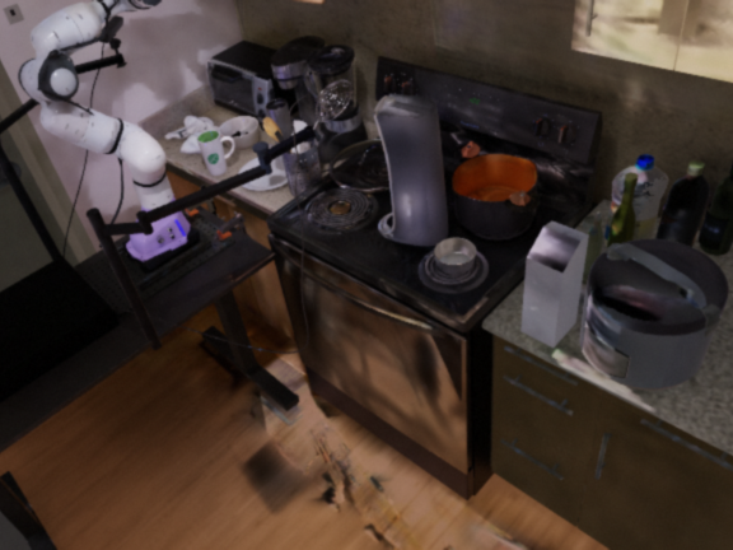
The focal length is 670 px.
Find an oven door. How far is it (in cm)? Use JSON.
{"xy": [410, 359], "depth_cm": 194.2}
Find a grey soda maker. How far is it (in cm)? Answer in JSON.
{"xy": [409, 173], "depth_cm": 177.0}
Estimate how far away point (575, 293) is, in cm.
158.7
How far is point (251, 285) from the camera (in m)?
2.846
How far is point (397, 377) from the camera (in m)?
2.060
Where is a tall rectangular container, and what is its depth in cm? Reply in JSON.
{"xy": [544, 307], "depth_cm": 157.7}
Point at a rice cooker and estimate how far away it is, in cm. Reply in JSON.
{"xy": [661, 310], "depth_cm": 134.8}
